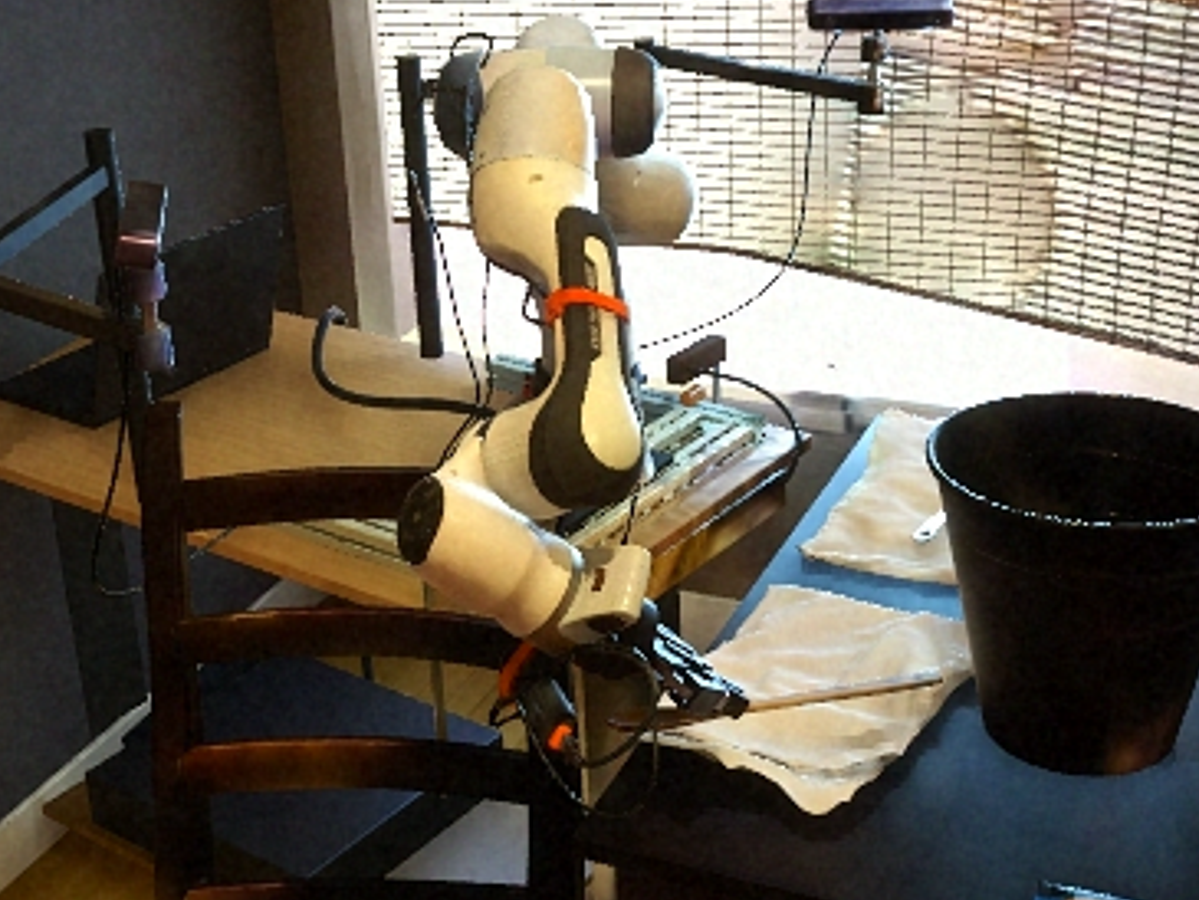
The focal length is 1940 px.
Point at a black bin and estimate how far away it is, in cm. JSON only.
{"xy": [1118, 596], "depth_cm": 157.8}
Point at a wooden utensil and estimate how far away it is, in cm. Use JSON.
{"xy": [924, 681], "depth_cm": 170.0}
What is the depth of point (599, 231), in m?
1.605
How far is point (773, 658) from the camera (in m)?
1.878
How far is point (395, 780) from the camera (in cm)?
189.3
